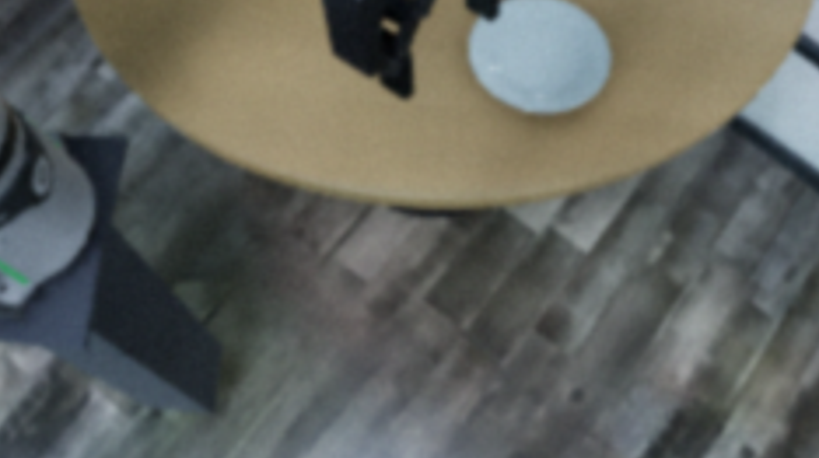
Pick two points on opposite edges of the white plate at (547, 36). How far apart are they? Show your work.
Physical span ≈ 15.3 cm
Edges: (469, 54), (608, 54)
Span in the image = 608 - 469 = 139 px
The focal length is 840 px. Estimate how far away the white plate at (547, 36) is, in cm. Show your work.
Depth = focal length · physical span / span in the image = 840 · 15.3 / 139 = 92.5 cm
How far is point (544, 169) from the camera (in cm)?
85.8
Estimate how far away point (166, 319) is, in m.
1.179
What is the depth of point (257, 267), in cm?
160.0
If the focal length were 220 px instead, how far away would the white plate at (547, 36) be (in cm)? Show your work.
Depth = focal length · physical span / span in the image = 220 · 15.3 / 139 = 24.2 cm
